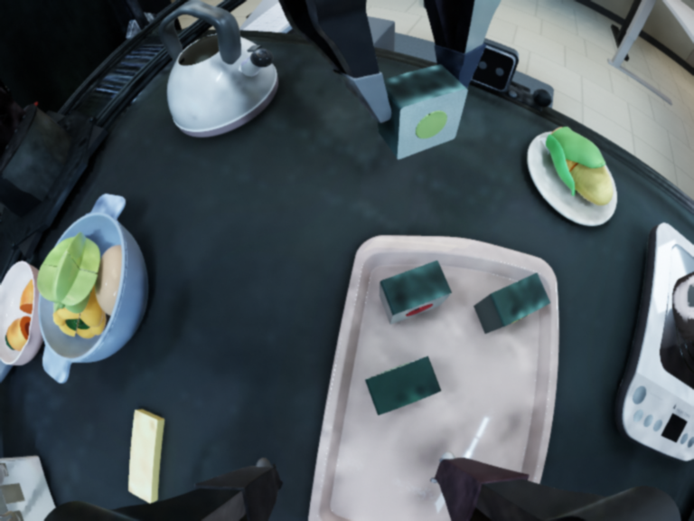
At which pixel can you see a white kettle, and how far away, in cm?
(231, 80), 24.5 cm

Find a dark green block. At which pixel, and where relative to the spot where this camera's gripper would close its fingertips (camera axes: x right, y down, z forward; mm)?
(415, 127), offset (28, -136, 45)

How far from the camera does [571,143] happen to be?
0.204 m

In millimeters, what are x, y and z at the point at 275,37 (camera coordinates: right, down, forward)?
(-94, -293, 343)

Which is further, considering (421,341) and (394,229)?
(394,229)

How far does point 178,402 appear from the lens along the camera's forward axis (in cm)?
20.1

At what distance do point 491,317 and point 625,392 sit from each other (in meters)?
0.126

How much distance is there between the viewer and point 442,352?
198 mm

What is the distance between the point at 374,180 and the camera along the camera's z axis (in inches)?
9.80

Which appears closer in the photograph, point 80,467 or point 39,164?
point 80,467

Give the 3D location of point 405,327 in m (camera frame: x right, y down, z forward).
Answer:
(0.038, 0.044, 0.206)

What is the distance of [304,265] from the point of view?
0.229 m

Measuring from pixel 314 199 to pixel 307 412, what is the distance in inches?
6.19

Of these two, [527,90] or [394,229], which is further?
[527,90]

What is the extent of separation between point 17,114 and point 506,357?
566mm

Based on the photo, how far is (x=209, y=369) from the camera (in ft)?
0.684

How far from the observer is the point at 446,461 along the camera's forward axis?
0.280ft

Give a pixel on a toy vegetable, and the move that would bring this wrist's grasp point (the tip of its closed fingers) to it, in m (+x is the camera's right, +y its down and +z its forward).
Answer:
[581,154], offset (0.182, -0.158, 0.103)

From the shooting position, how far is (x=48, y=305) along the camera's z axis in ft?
0.627

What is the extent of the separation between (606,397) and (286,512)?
0.822 ft
